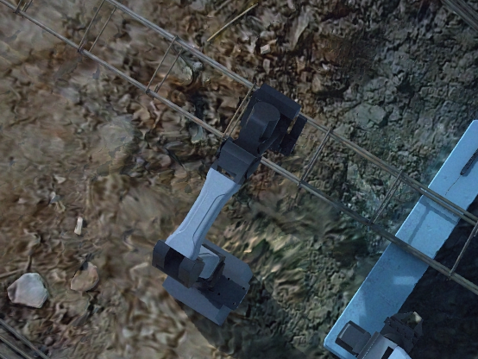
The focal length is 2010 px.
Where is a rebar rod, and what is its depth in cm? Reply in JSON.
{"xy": [22, 337], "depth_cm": 462.1}
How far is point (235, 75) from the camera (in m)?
4.431
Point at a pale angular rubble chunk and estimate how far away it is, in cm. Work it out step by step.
Pixel: (22, 293)
Edges: (7, 290), (47, 290)
Size in pixels = 47 - 7 = 40 px
True size: about 9.1 cm
Depth = focal length * true size / size in pixels = 2010 * 9.1 / 40 = 457.3 cm
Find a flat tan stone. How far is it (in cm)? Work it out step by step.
Pixel: (89, 272)
Edges: (76, 290), (95, 265)
Size in pixels = sqrt((95 - 76)^2 + (290 - 265)^2) = 31 px
True size: about 7.2 cm
Depth = focal length * true size / size in pixels = 2010 * 7.2 / 31 = 466.8 cm
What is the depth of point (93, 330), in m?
4.641
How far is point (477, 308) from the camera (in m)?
4.559
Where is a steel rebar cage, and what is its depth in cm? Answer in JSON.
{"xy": [361, 219], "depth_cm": 435.0}
